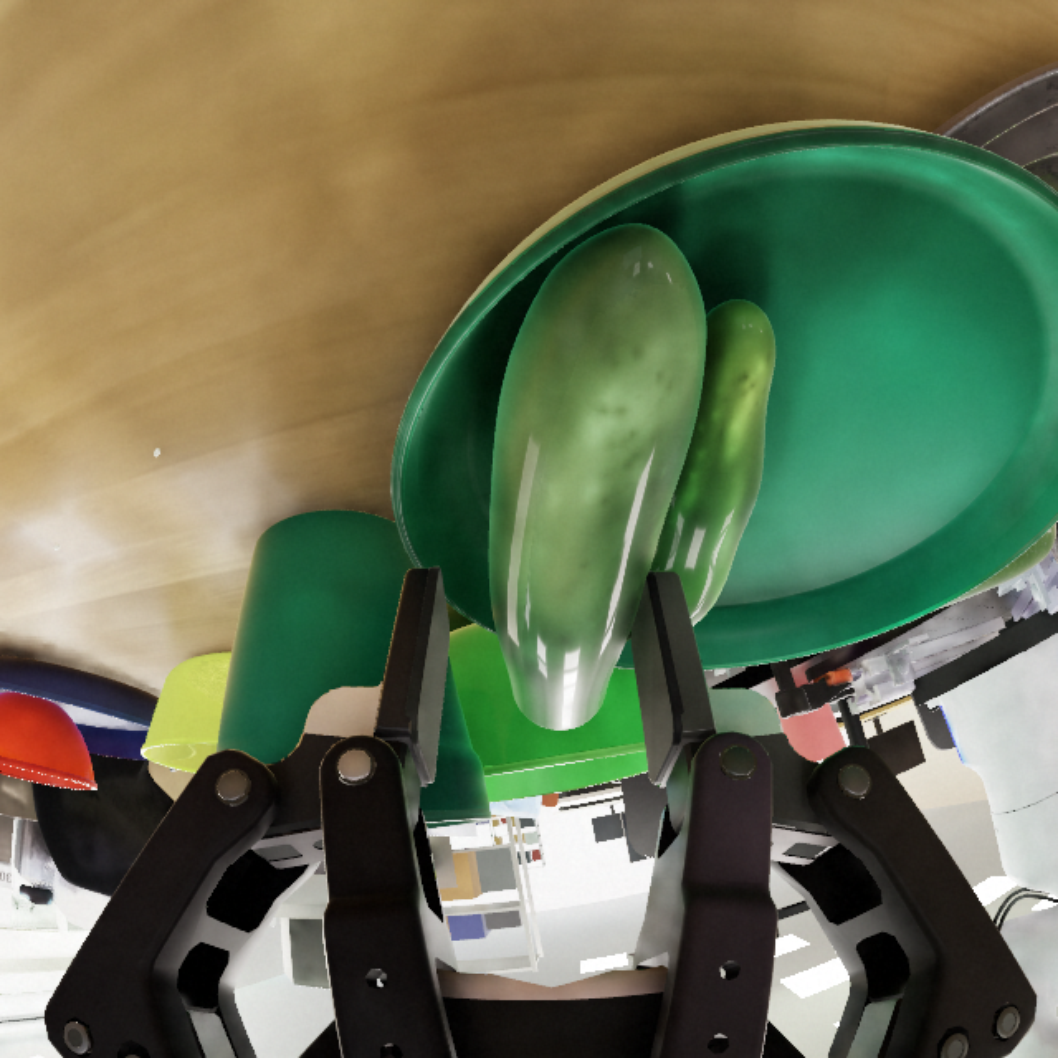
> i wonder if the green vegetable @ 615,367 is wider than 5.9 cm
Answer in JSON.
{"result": false}
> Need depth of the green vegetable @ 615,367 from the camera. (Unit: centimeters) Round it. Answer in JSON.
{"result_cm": 6}
